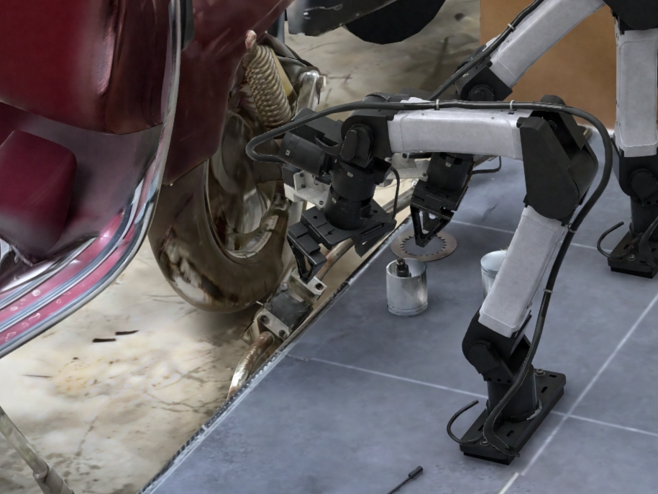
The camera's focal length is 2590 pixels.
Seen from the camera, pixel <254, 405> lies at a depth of 3.5m.
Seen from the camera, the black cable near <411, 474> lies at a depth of 3.3m.
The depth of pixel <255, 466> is 3.3m.
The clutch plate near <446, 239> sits 3.8m from the camera.
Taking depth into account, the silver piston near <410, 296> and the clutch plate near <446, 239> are 0.2m apart.
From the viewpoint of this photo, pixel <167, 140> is 3.5m away.
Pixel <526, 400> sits 3.3m from the camera.
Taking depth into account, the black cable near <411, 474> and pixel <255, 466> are 0.2m apart.
